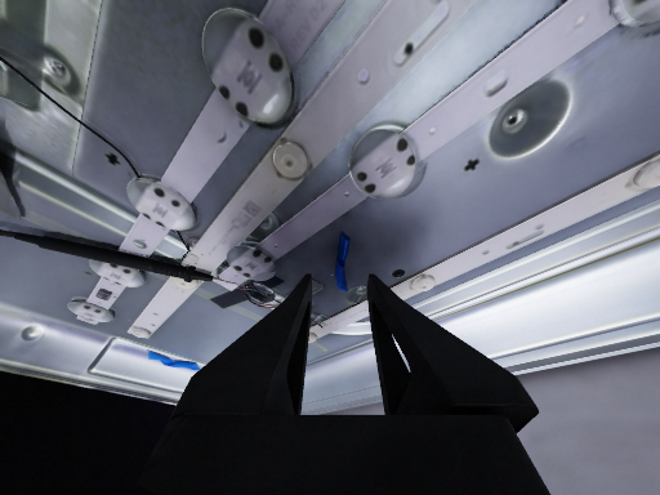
Robot, how far forward along the tool axis is the black test probe at (121, 257) from your fingertips?
Answer:
0.7 cm
Robot, how far forward along the tool axis is the long blue tape scrap at (342, 255) from your fingertips?
Answer:
0.7 cm
Robot, how far forward along the tool axis is the blue tape scrap at (160, 357) from your fingertips?
A. 5.6 cm
B. 3.0 cm
Answer:
B
Robot, how far forward along the tool axis is the spot at (236, 172) from your fingertips?
Answer:
0.5 cm
Robot, how far forward along the tool axis is the spot at (68, 248) from your fingertips?
Answer:
0.5 cm
Robot, how far forward along the tool axis is the spot at (571, 259) from your fingertips?
Answer:
0.7 cm
Lateral offset, tool tip to the black test probe at (121, 257)?
A. left: 12.5 cm
B. right: 12.5 cm
Answer:
A
Sideways, where's the blue tape scrap at (160, 357) compared to the fingertips?
A. left: 18.6 cm
B. right: 18.6 cm
Answer:
A
